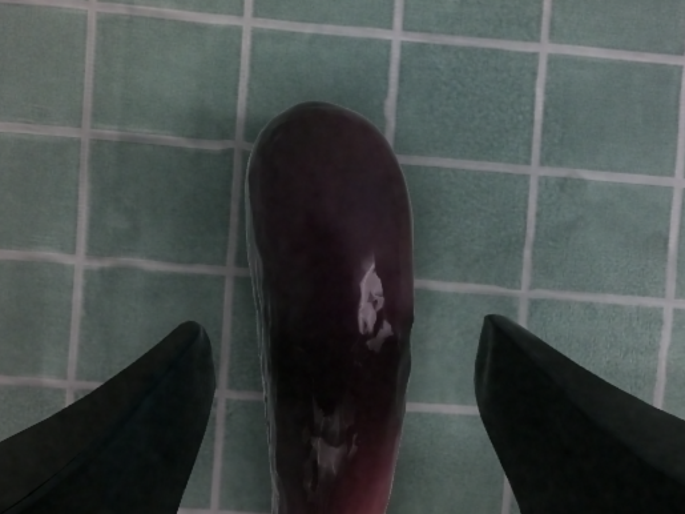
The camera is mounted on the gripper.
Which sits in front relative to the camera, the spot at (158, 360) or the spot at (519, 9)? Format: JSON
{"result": "spot at (158, 360)"}
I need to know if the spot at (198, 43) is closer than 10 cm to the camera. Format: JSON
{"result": false}
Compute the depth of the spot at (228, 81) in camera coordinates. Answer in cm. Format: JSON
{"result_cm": 14.7}
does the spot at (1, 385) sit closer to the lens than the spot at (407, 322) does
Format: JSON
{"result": false}
